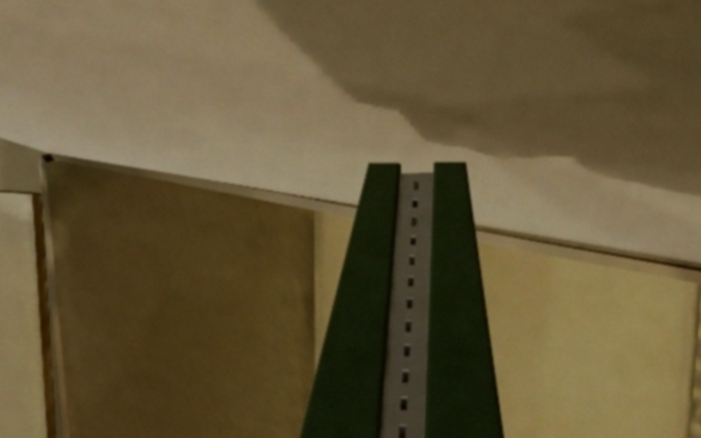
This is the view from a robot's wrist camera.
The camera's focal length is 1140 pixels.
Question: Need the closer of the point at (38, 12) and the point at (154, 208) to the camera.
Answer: the point at (38, 12)

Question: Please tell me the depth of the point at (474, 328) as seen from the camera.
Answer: about 13 centimetres

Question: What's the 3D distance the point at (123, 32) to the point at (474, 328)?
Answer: about 7 centimetres

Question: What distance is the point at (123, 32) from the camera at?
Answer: about 17 centimetres

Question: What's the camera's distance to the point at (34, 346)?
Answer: about 41 centimetres

